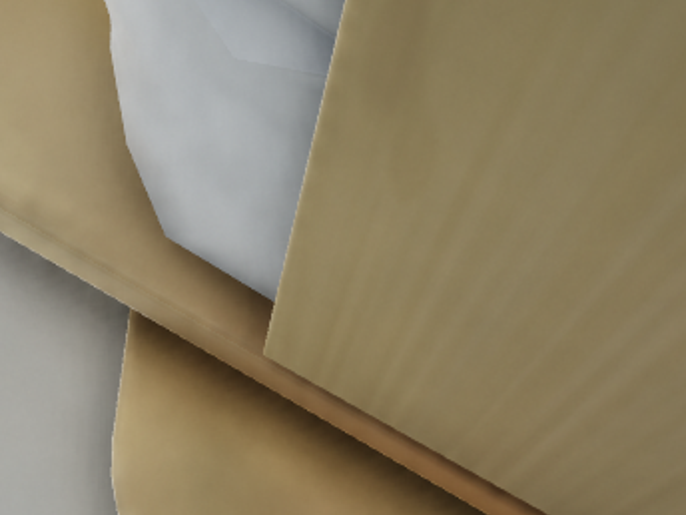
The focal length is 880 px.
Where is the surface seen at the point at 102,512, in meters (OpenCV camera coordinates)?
(-0.035, 0.037, 0.123)

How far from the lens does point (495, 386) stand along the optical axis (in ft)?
0.306

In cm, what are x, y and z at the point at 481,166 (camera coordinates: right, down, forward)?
(1.0, -0.7, 7.2)

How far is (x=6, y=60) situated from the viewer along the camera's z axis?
0.441ft

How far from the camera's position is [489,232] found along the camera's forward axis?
7.7cm

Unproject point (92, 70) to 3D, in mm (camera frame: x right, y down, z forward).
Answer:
(-39, -29, 136)

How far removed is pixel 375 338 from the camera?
9.7cm

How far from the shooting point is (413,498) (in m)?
0.123

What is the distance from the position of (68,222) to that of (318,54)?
54 millimetres

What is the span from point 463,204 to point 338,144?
12mm

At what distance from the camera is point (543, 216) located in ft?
0.240

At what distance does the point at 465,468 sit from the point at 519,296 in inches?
1.40

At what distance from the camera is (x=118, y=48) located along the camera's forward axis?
0.391 ft

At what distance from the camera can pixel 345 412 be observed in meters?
0.115

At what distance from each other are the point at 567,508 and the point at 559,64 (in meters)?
0.060

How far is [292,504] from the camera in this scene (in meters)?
0.119
